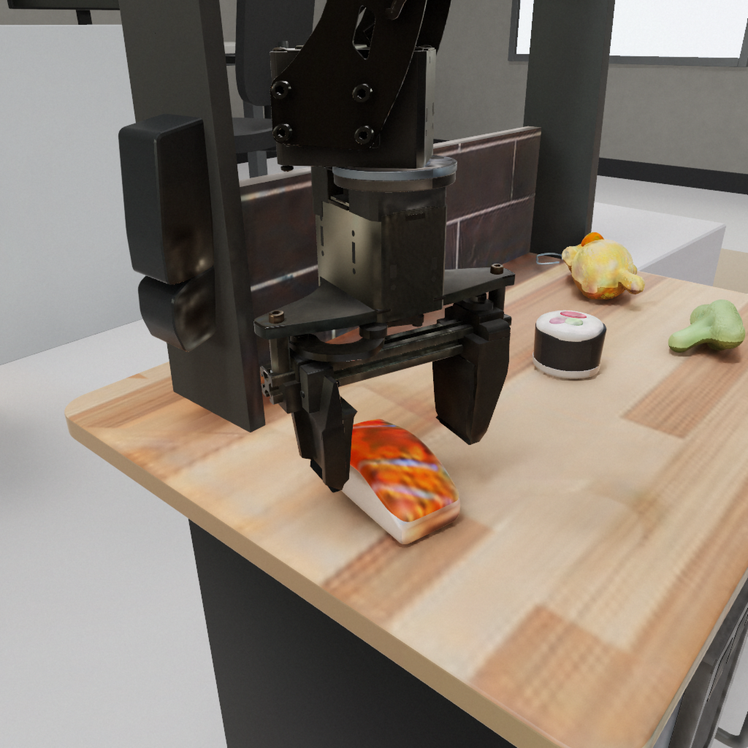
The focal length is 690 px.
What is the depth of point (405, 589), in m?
0.230
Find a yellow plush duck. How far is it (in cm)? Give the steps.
Position in the image: (615, 275)
Edge pixels: (578, 289), (611, 240)
Span in pixels = √((611 - 578)² + (289 - 240)²) = 59 px
Actual span ≈ 3.8 cm
Depth = focal length × actual span / span in pixels = 690 × 3.8 / 59 = 44.4 cm
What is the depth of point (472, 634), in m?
0.213
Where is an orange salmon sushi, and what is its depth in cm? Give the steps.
Position in the image: (399, 475)
Edge pixels: (366, 513), (427, 447)
Span in pixels = √((427 - 366)² + (513 - 447)²) = 90 px
Actual span ≈ 3.4 cm
Depth = focal length × actual span / span in pixels = 690 × 3.4 / 90 = 26.1 cm
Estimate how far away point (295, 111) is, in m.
0.196
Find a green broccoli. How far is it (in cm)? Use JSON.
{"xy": [711, 326], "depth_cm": 38.5}
